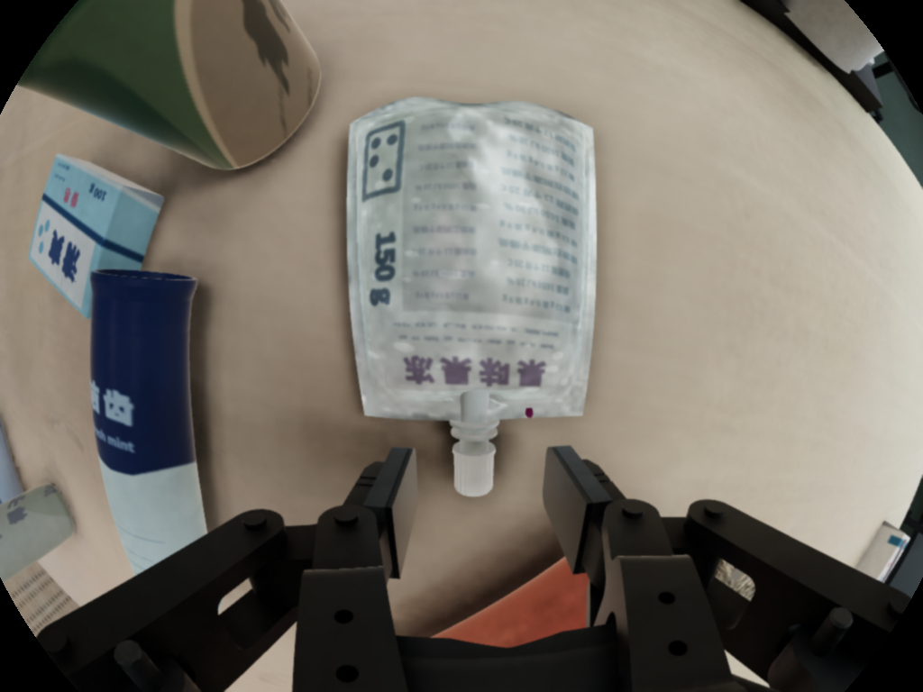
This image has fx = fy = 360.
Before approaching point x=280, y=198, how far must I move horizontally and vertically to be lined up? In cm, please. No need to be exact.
8 cm to the left; 10 cm up
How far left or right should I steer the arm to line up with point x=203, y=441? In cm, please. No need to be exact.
13 cm to the left
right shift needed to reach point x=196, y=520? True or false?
false
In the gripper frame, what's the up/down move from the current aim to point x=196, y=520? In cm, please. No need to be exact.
4 cm down
